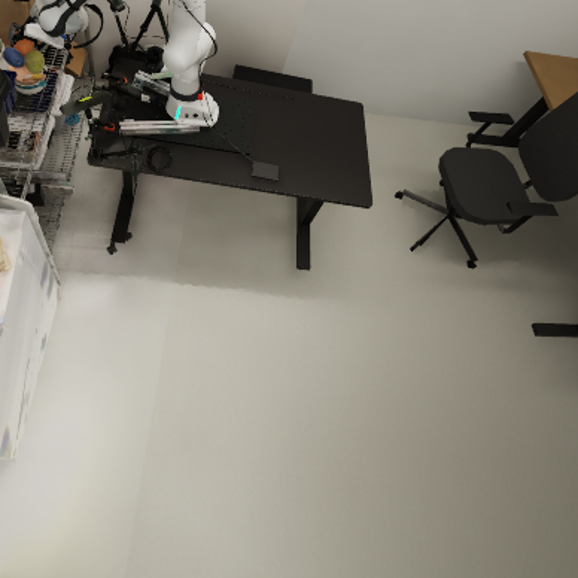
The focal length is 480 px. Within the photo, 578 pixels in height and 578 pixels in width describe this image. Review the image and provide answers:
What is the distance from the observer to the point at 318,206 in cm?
252.1

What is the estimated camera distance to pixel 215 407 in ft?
7.668

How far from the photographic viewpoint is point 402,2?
2.443m

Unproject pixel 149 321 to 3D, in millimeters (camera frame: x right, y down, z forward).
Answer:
(-710, 132, 2378)

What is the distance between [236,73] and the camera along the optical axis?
2682 millimetres

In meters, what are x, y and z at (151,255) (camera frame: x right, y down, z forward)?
(-0.753, -0.202, 2.492)

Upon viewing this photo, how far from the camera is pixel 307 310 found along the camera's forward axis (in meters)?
2.638

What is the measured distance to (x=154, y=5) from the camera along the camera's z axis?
1701 millimetres

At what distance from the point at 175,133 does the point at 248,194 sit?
944 millimetres

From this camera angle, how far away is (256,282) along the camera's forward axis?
2611 mm

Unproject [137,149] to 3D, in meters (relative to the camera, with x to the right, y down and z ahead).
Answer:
(-0.539, -0.498, 1.562)

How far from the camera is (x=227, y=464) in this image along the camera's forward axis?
7.463 ft

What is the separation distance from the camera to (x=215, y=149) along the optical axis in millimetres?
1917

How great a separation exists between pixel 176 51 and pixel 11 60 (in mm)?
609
